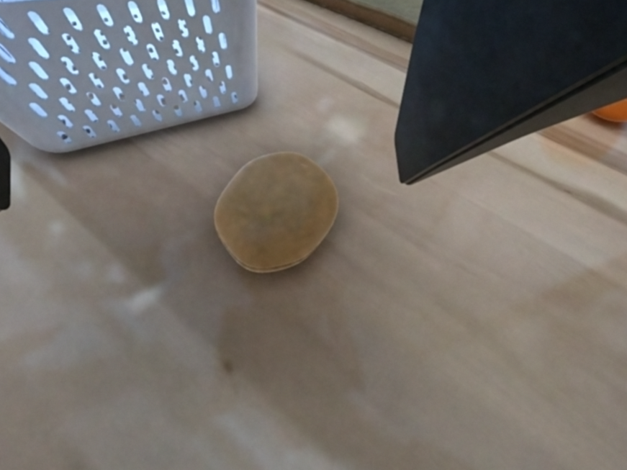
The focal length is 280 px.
Question: Looking at this photo, what's the depth of pixel (x=220, y=445) (millimetres)? Tell me briefly.
Answer: 101 millimetres.

Question: Looking at this photo, what's the depth of pixel (x=20, y=93) (millimetres)? Tell me briefly.
Answer: 128 millimetres.

Question: Looking at this photo, what's the depth of pixel (x=479, y=168) (millimetres)? Tell me briefly.
Answer: 170 millimetres.

Question: Looking at this photo, what's the depth of pixel (x=285, y=244) (millimetres)? Tell me briefly.
Answer: 106 millimetres.

Question: Looking at this photo, what's the depth of pixel (x=273, y=286) (millimetres)? Tell me briefly.
Answer: 129 millimetres.

Question: Looking at this photo, what's the depth of pixel (x=262, y=233) (millimetres)? Tell me briefly.
Answer: 101 millimetres.

